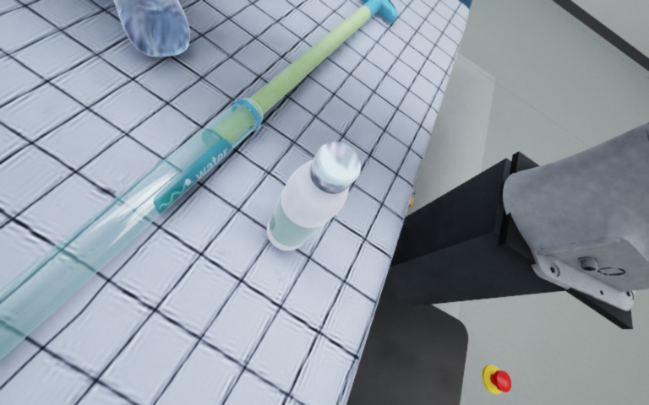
Question: what depth is point (543, 188) at
(Unit: millimeters) Digits only.
Answer: 332

Question: From this vantage point, how far off is point (597, 238)? (Unit: millimeters) Digits only.
Answer: 288

Question: Can you tell how far point (595, 180) is from the camera? (Unit: millimeters) Digits only.
Answer: 288

Question: Find the distance between point (535, 276) and the camera. (Unit: millimeters) Digits only.
Answer: 379

Question: What's the distance to point (605, 197) from the camera position? (Unit: millimeters) Digits only.
Answer: 281

Question: In this picture, how far from the camera is point (586, 268)? (Unit: millimeters) Digits only.
Answer: 320

Question: How far is point (516, 262) from me, looking through this camera? (Unit: millimeters) Digits only.
Answer: 375

Question: How far is it from point (605, 197) over to point (595, 180)? (Unit: millimeters) Digits only.
Answer: 19

